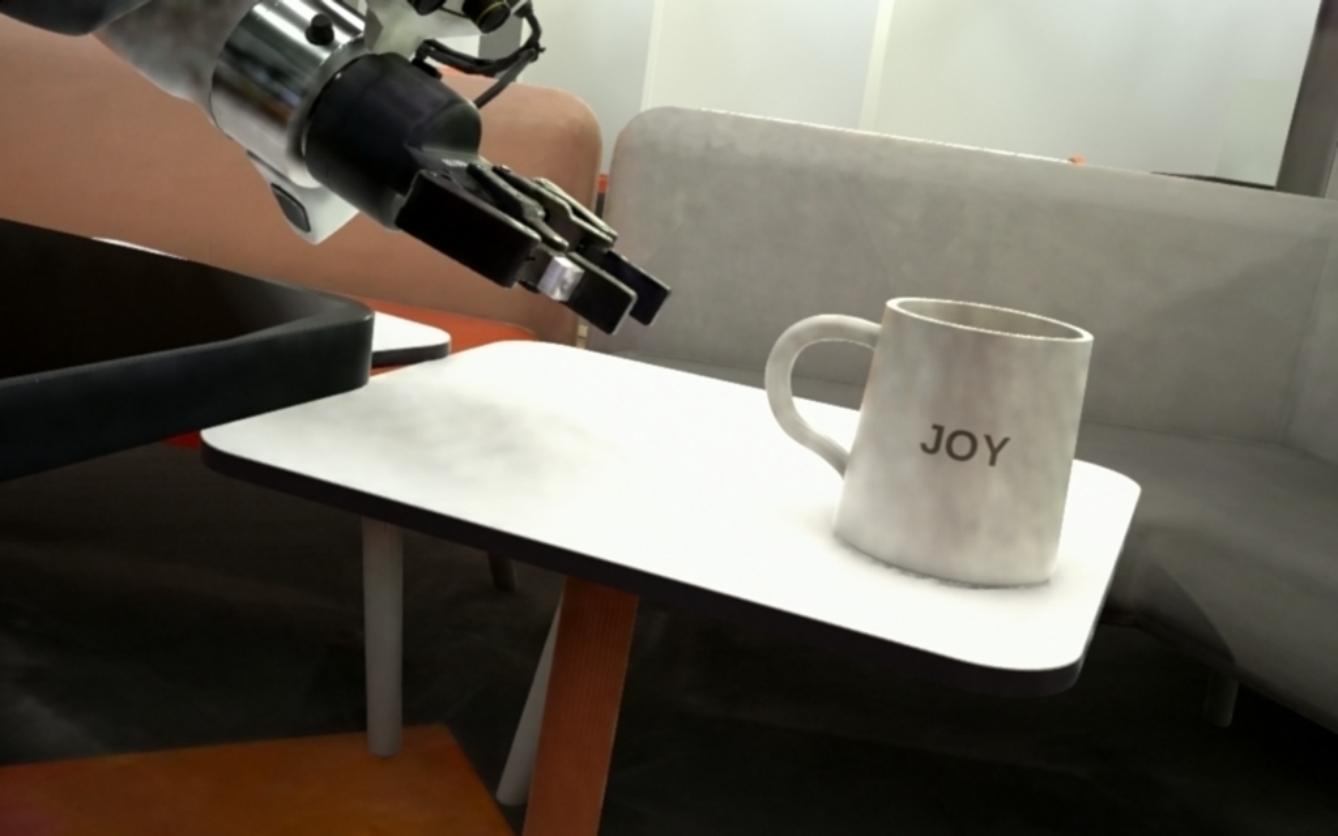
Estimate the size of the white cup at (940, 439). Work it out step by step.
Real span ≈ 13.1 cm
Endpoints: (771, 411), (1072, 461)
Span in pixels = √((1072 - 771)² + (461 - 411)²) = 305 px
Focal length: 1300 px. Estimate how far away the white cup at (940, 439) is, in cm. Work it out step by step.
Depth = focal length × real span / span in pixels = 1300 × 13.1 / 305 = 55.8 cm
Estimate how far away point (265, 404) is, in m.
0.252
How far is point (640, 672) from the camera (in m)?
1.887
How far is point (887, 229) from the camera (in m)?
1.793
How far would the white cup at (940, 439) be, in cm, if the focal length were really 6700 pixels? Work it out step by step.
Depth = focal length × real span / span in pixels = 6700 × 13.1 / 305 = 287.8 cm
